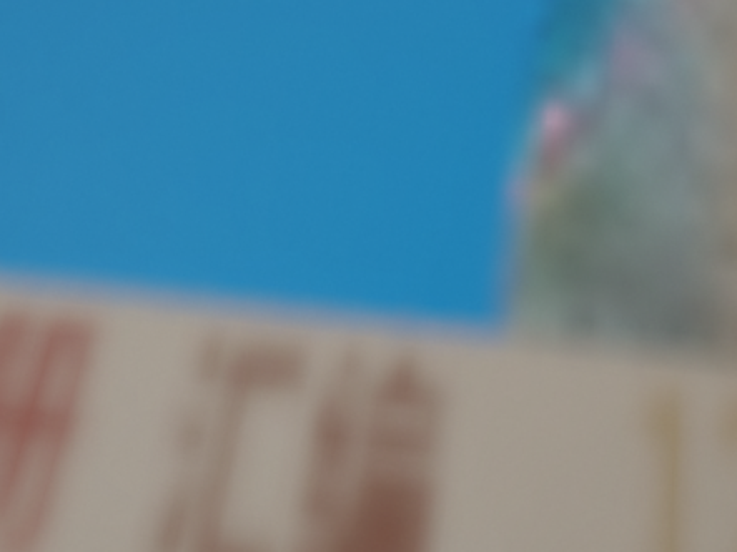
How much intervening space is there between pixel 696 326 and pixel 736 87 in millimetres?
48

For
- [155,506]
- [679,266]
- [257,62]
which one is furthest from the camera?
[257,62]

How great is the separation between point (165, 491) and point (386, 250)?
0.050 meters

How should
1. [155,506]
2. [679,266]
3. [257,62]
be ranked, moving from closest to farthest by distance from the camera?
[155,506] < [679,266] < [257,62]

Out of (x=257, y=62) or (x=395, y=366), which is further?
(x=257, y=62)

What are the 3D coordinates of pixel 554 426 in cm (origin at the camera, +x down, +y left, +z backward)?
(2.1, -2.6, -20.3)

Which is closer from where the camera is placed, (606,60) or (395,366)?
(395,366)

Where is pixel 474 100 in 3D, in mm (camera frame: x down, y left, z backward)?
(-28, -17, -236)

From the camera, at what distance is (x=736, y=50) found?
242 millimetres

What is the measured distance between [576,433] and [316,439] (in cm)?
3.6

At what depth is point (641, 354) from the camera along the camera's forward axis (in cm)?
20.9

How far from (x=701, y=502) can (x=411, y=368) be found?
0.146 feet

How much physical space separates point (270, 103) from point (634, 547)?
93 millimetres

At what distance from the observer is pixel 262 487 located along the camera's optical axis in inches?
7.77

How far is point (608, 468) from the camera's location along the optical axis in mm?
199

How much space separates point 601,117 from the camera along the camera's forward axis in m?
0.234

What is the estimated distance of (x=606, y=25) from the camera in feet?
0.805

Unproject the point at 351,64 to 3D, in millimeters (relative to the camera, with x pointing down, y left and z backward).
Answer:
(-35, 3, -240)

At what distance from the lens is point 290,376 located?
207 mm

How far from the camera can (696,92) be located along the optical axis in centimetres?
23.7

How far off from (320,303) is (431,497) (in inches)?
1.39

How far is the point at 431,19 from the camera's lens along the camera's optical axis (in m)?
0.246

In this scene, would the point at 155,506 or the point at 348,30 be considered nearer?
the point at 155,506
